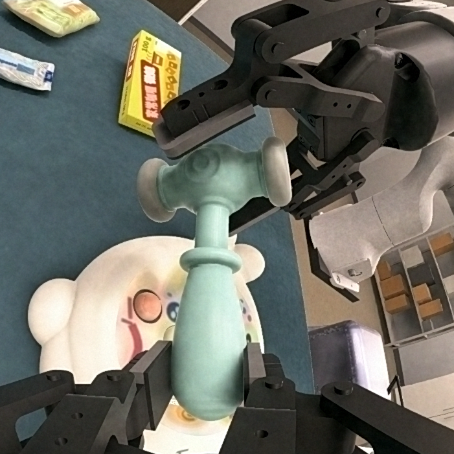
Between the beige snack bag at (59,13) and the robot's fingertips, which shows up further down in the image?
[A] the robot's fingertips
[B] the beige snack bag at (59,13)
[A]
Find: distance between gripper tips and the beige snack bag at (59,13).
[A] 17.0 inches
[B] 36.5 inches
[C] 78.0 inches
[A]
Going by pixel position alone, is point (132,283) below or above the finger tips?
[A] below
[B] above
[B]
